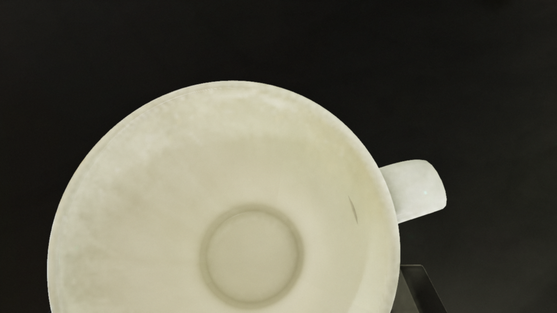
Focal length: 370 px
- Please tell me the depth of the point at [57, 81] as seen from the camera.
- About 21.8cm.
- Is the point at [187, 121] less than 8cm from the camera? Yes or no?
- No.
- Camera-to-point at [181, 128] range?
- Close to 11.0cm.
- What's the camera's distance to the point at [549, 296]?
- Roughly 18.7cm.
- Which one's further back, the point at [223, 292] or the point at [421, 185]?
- I think the point at [223, 292].
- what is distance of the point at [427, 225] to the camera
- Somewhere near 19.7cm.
